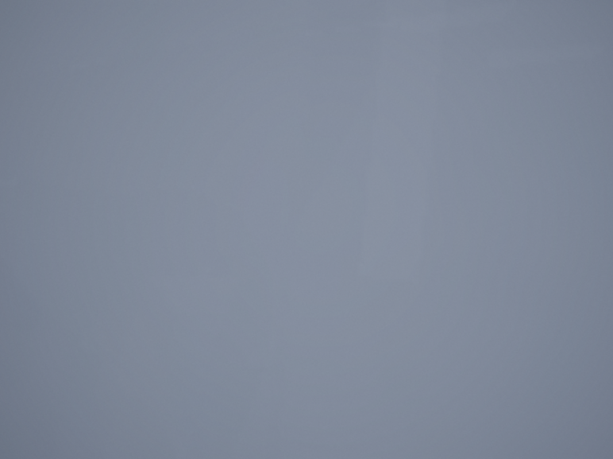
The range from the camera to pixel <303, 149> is 384 millimetres.
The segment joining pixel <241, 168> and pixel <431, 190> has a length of 41 millimetres.
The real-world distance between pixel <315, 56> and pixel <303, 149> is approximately 14 millimetres.
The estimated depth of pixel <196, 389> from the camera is 400 millimetres.
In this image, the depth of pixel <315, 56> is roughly 383 millimetres.
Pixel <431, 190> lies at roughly 365 millimetres from the camera.
